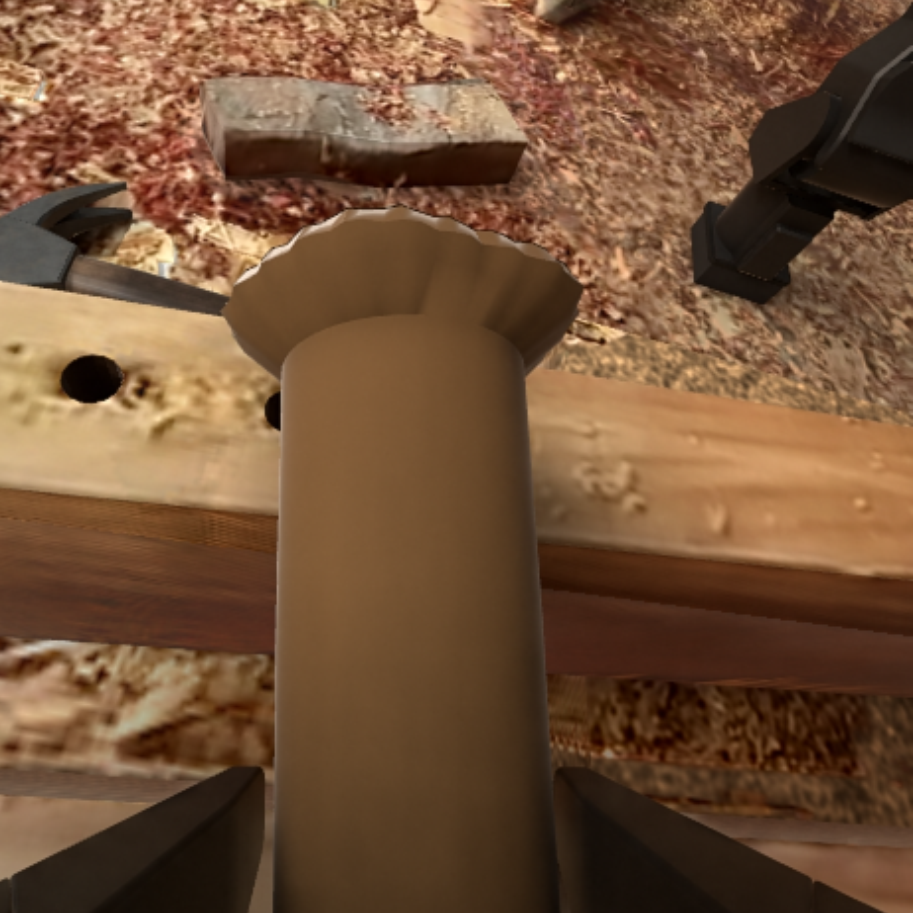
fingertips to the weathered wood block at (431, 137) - 0.424 m
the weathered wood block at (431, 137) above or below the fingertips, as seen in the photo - above
